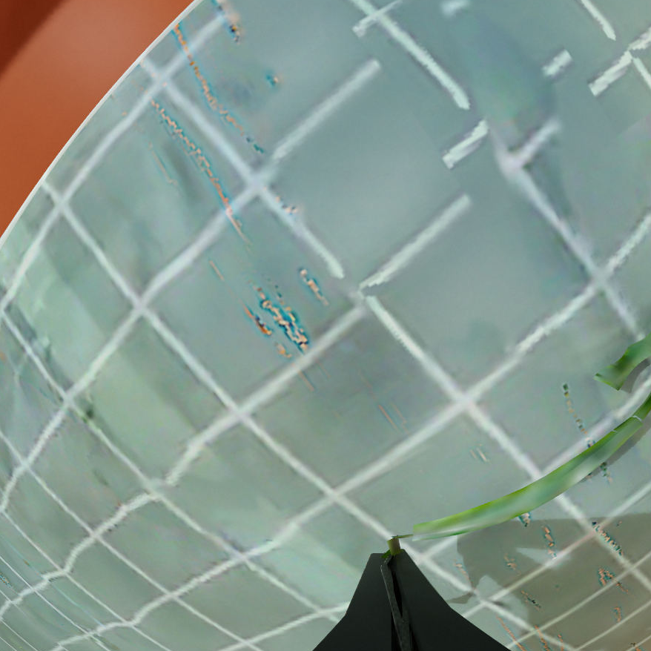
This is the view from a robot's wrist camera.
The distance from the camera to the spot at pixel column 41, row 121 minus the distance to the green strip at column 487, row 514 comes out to 204 millimeters.
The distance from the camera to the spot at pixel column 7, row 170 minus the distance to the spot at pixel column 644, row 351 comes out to 206 millimeters.
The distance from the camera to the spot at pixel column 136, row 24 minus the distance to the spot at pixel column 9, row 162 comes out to -42 millimeters.
